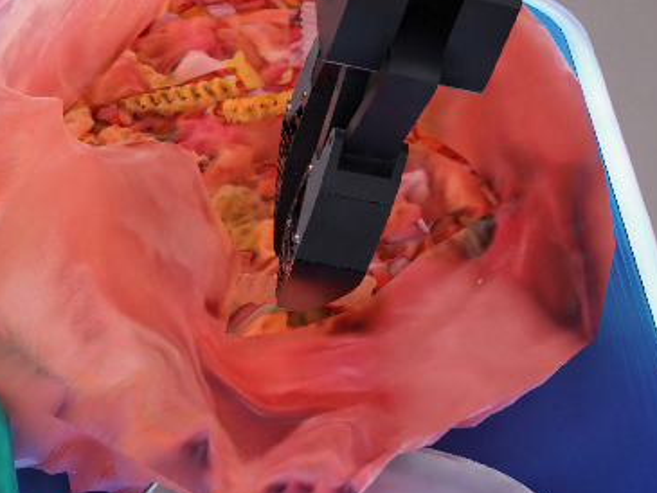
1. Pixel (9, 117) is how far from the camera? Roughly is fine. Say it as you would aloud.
twenty-seven inches
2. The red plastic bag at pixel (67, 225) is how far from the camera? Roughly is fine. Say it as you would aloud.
twenty-seven inches
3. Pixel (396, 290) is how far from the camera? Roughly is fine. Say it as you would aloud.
twenty-nine inches
